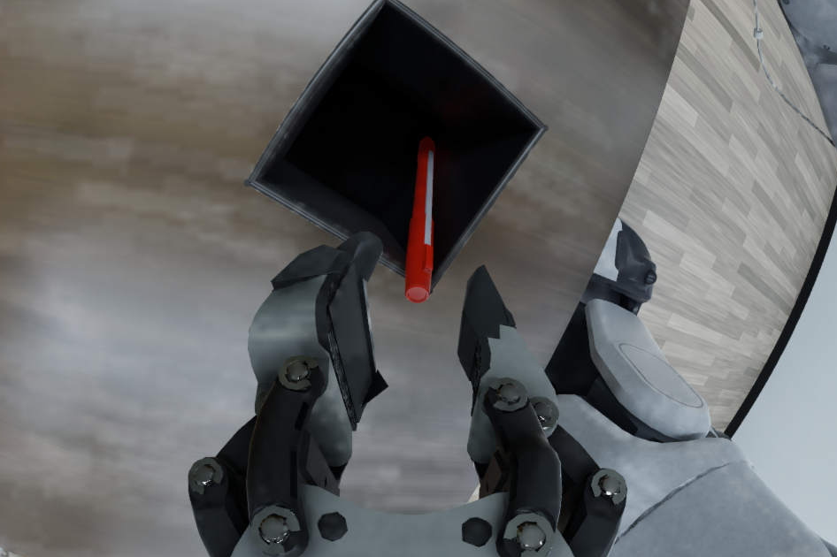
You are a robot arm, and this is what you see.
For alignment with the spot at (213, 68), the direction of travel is left.
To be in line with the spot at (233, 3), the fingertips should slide 12.1 cm left.
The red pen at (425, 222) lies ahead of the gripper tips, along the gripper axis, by 4.5 cm.
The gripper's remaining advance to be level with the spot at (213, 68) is 13.8 cm.
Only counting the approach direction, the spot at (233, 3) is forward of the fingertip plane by 15.7 cm.
